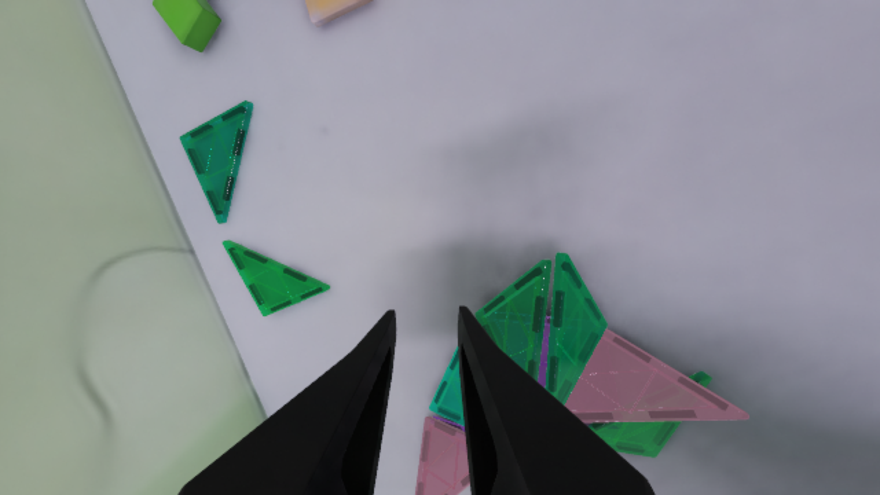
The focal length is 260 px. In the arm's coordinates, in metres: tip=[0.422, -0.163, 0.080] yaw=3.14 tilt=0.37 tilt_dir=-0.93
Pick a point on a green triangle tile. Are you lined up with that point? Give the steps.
Green triangle tile: pixel (568, 362)
Where the gripper would land: (453, 267)
Error right in the image: about 0.073 m
Error up in the image: about -0.039 m
Image right, in the arm's axes = (cos(yaw), sin(yaw)) = (cos(3.14), sin(3.14)) = (-1.000, 0.002)
Image up, in the arm's axes = (-sin(yaw), cos(yaw)) = (-0.002, -1.000)
Move = error right * image right + error up * image up = 0.073 * (-1.000, 0.002) + (-0.039) * (-0.002, -1.000) = (-0.073, 0.039) m
New position = tip + move = (0.422, -0.163) + (-0.073, 0.039) = (0.349, -0.124) m
Length of the move = sqrt((-0.073)^2 + 0.039^2) = 0.083 m
Lined up (within 0.02 m)? 0.083 >= 0.02, so no
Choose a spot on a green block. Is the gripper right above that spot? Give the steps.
Green block: pixel (198, 25)
Where the gripper would land: (453, 267)
Error right in the image: about -0.173 m
Error up in the image: about 0.156 m
Image right, in the arm's axes = (cos(yaw), sin(yaw)) = (cos(3.14), sin(3.14)) = (-1.000, 0.002)
Image up, in the arm's axes = (-sin(yaw), cos(yaw)) = (-0.002, -1.000)
Move = error right * image right + error up * image up = -0.173 * (-1.000, 0.002) + 0.156 * (-0.002, -1.000) = (0.173, -0.156) m
New position = tip + move = (0.422, -0.163) + (0.173, -0.156) = (0.595, -0.319) m
Length of the move = sqrt(0.173^2 + (-0.156)^2) = 0.233 m
Lined up (within 0.02 m)? 0.233 >= 0.02, so no
